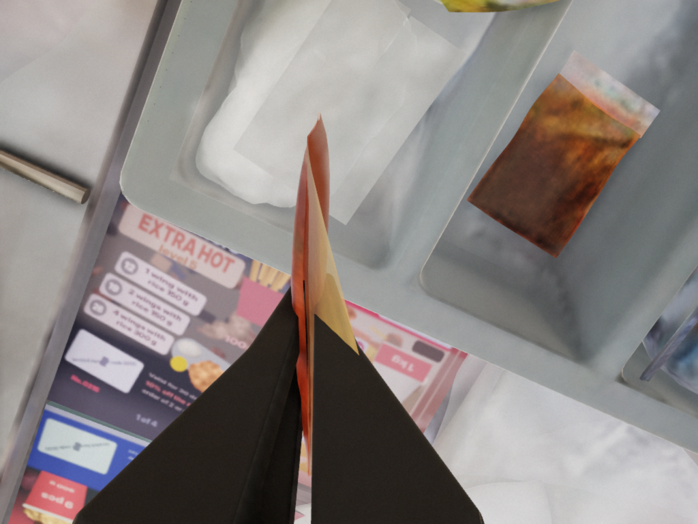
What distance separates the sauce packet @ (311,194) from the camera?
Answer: 0.092 m
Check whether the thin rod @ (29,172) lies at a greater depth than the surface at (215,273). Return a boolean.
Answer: false
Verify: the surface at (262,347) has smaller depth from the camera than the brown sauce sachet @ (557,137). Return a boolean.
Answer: true
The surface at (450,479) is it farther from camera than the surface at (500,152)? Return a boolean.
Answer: false
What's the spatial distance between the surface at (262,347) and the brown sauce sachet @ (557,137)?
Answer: 0.238 m
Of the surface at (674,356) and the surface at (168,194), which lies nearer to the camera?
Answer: the surface at (168,194)
